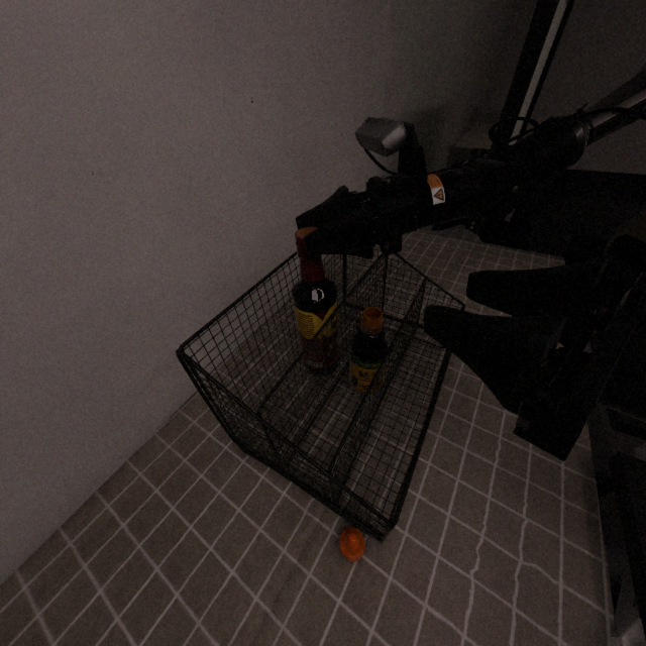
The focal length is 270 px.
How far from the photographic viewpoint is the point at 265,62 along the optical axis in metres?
0.415

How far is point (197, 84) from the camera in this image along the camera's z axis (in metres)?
0.338

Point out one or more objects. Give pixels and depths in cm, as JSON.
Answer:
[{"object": "black wire rack", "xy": [344, 512], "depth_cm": 31.6}]

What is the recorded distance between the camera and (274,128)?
0.470 meters

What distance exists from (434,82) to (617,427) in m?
1.496

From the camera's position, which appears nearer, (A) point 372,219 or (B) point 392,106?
(A) point 372,219

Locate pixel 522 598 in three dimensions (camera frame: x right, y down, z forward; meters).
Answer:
(0.214, 0.295, 0.288)

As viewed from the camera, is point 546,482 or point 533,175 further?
point 546,482

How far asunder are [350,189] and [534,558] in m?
0.850

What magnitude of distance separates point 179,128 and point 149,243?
14.7cm

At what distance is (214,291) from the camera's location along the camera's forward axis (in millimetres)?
464

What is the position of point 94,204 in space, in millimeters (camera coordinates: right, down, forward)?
(-242, -126, 285)

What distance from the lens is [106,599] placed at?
0.997 ft

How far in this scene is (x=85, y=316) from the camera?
12.13 inches

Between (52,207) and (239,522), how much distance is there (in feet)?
1.348

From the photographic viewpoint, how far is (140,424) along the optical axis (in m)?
0.416

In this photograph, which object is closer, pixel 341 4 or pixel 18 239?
pixel 18 239

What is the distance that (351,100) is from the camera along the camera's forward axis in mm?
661
